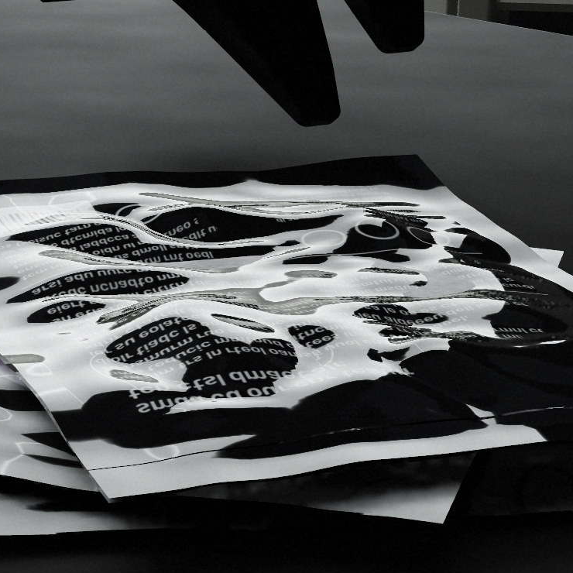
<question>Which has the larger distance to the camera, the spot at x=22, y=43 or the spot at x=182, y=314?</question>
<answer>spot at x=22, y=43</answer>
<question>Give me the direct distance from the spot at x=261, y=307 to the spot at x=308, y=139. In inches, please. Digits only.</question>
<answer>8.2</answer>
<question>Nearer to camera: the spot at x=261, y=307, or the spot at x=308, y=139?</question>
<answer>spot at x=261, y=307</answer>
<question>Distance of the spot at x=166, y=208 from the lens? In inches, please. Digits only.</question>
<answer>17.6</answer>
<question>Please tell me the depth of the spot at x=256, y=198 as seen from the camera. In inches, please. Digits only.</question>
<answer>18.5</answer>
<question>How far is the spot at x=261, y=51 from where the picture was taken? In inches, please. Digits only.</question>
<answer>19.8</answer>
